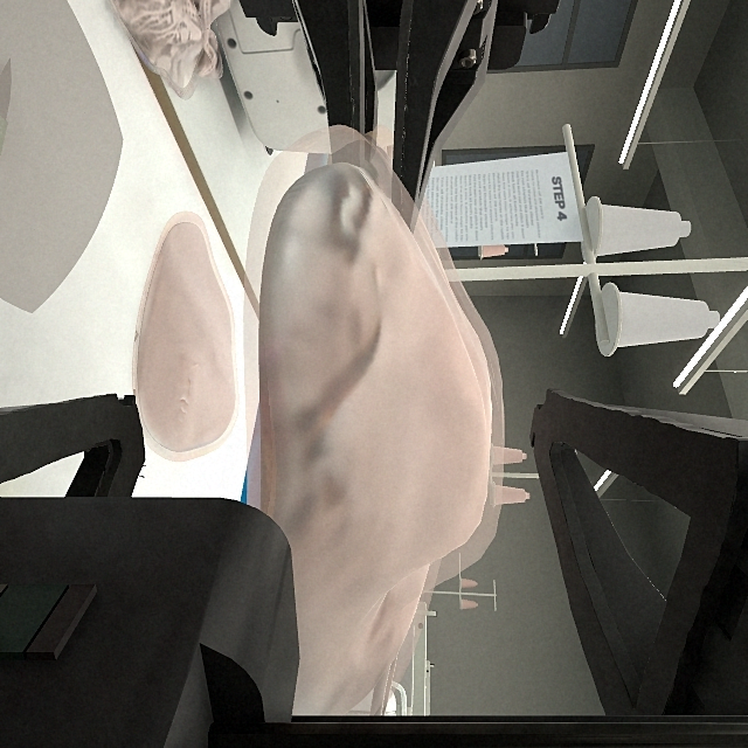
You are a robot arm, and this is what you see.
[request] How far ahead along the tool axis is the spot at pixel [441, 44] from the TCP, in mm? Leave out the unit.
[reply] 46
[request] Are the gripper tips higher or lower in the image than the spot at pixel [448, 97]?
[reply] lower
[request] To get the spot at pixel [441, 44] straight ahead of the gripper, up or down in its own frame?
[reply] up
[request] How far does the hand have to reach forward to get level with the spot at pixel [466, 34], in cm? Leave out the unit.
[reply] 7.5
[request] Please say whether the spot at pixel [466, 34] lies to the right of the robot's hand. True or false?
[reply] true
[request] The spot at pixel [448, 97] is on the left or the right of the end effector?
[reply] right
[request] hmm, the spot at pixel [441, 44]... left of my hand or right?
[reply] right
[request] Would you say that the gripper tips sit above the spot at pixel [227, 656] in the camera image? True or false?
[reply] true
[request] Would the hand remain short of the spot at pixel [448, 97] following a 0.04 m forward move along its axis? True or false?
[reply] true
